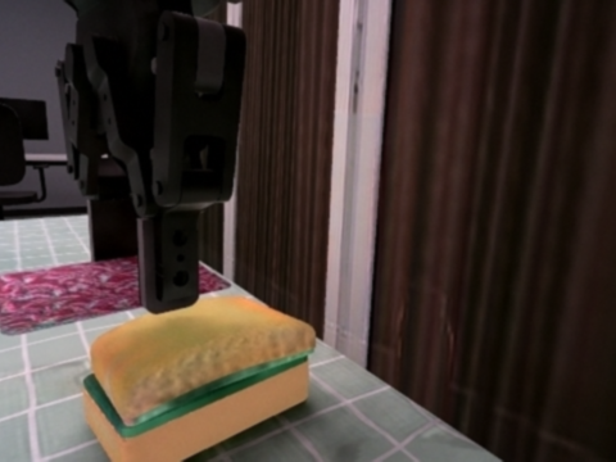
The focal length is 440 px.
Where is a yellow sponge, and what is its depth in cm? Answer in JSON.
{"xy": [145, 384], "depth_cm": 18.6}
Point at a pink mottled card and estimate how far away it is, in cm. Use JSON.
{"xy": [12, 302], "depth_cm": 16.6}
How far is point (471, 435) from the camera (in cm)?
41.9
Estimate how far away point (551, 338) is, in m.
0.365
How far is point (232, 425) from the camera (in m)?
0.223
